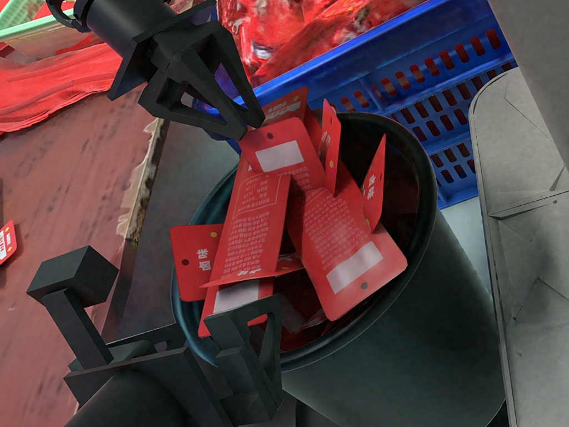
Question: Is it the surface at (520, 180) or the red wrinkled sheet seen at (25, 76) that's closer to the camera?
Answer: the surface at (520, 180)

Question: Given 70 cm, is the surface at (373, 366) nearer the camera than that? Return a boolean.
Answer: true

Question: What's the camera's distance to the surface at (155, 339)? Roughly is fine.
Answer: roughly 50 cm

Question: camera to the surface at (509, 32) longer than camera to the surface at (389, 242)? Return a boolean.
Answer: false

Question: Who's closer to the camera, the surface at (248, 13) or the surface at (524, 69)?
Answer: the surface at (524, 69)

